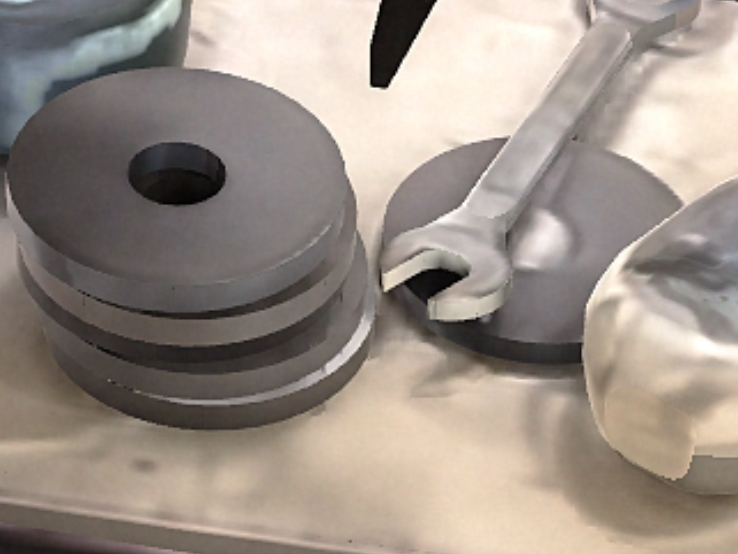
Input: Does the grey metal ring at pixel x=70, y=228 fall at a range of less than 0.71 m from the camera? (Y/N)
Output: N
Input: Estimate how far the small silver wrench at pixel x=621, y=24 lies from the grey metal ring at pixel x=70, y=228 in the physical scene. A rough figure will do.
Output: 0.18 m
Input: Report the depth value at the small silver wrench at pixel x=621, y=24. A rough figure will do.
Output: 1.16 m
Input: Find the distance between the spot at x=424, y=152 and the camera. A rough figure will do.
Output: 1.14 m
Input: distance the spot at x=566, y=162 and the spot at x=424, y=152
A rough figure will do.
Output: 0.03 m
